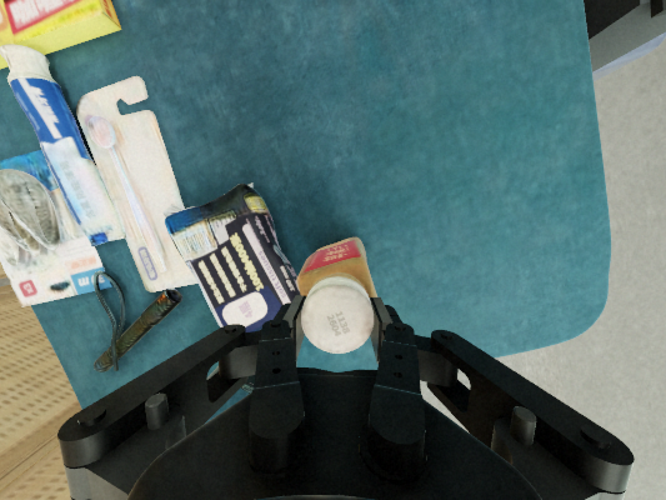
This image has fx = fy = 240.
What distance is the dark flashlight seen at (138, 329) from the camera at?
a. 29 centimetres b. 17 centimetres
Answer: a
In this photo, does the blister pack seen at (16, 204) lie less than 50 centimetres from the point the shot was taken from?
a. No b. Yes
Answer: b
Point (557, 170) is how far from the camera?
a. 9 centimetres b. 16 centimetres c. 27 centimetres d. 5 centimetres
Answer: c
